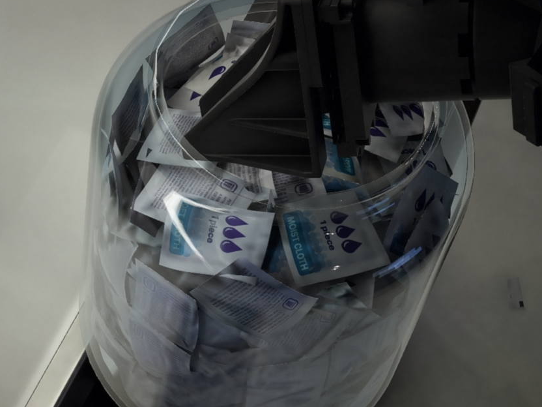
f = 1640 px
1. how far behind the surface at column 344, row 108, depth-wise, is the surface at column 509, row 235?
329 millimetres
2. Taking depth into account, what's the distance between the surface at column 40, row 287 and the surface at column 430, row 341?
261 millimetres
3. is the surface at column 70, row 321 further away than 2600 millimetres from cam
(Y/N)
N
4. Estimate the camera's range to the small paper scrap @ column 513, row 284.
1125 millimetres
